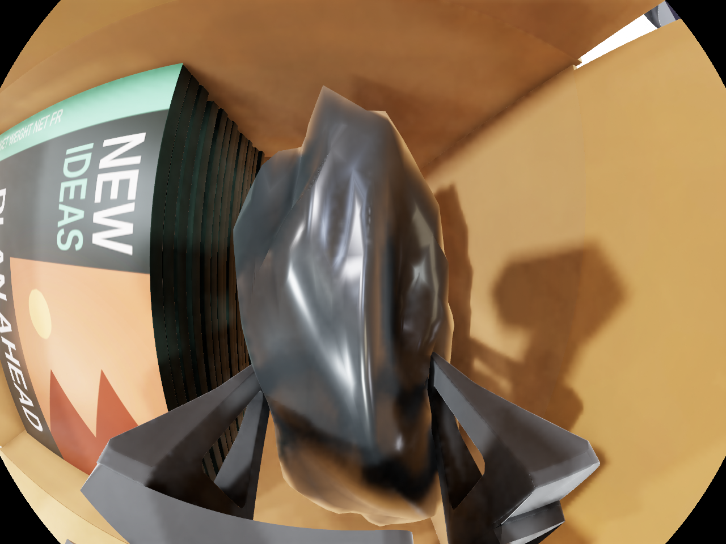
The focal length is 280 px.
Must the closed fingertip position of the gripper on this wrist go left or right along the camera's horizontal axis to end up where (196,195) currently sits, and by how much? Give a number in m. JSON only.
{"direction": "left", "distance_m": 0.080}

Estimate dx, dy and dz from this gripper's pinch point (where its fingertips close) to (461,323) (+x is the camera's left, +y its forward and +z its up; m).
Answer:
(-0.067, 0.049, 0.009)

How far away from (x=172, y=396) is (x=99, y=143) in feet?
0.434

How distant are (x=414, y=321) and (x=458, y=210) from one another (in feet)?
0.337

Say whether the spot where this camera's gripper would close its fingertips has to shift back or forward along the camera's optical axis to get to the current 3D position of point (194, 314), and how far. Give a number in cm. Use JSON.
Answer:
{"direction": "forward", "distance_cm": 2.1}

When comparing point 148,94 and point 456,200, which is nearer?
point 148,94

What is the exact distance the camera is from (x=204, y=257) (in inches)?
5.89

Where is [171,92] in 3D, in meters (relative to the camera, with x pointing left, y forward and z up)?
(0.084, 0.085, 0.079)

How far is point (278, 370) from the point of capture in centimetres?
7.5

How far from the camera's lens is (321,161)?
0.082 m

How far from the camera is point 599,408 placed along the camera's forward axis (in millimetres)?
57

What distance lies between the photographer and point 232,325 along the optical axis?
0.208 m

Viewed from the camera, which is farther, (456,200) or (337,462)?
(456,200)

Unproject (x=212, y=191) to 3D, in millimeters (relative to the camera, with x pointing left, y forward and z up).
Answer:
(92, 150, 49)

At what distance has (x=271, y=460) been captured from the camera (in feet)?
0.655

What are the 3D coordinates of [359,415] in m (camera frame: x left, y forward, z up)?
(0.001, 0.064, -0.036)

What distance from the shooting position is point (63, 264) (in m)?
0.087

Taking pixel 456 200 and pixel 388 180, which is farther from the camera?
pixel 456 200

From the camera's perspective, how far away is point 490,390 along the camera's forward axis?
0.119 metres

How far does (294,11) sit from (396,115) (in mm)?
97

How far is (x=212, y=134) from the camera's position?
128mm

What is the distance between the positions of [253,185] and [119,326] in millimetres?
94

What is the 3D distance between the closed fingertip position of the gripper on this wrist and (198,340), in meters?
0.090

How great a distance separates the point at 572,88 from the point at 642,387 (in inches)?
4.04

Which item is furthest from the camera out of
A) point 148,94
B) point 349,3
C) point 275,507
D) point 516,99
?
point 275,507

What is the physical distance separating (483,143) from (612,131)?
0.092 meters

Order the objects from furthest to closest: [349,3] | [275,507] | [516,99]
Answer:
[275,507] → [516,99] → [349,3]
